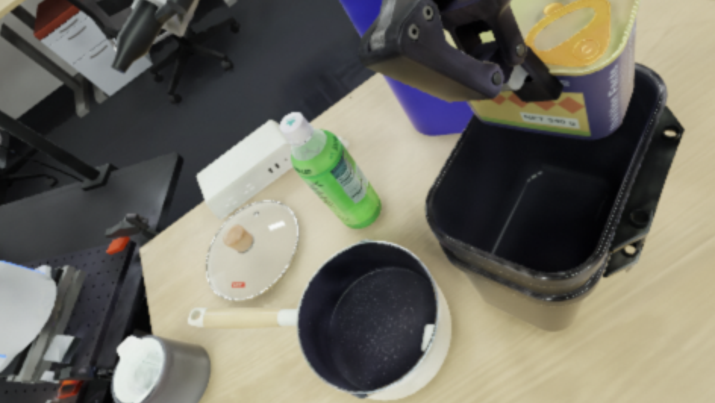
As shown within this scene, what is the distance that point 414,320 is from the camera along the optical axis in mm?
482

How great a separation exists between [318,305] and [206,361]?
19.8 centimetres

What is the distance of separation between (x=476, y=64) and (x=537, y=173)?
34.1 cm

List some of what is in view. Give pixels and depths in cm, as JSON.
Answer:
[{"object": "white box", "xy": [234, 182], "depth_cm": 66.0}, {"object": "gray cup", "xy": [190, 378], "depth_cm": 52.7}, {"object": "green bottle", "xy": [364, 203], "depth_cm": 53.7}, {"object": "glass lid", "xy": [243, 270], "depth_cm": 59.8}, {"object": "black landfill bin", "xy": [535, 311], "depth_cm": 34.9}, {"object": "white pot", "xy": [371, 284], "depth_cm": 52.7}]

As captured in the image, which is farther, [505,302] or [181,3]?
[505,302]

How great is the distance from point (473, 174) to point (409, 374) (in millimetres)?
199

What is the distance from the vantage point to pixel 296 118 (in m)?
0.434

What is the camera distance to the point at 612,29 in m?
0.180

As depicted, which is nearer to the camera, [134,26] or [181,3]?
[181,3]

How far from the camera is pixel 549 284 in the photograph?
255mm

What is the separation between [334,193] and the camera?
496mm

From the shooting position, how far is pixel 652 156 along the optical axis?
10.39 inches

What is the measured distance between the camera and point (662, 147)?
0.864 feet

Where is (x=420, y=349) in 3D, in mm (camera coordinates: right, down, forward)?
(73, 170, 462)

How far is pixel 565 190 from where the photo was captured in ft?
1.439

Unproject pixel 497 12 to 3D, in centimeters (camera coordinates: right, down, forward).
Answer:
(5.6, -7.5, 15.6)

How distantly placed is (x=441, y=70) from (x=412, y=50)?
0.015 m

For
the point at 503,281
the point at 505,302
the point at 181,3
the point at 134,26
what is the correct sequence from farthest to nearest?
the point at 505,302 > the point at 503,281 > the point at 134,26 > the point at 181,3
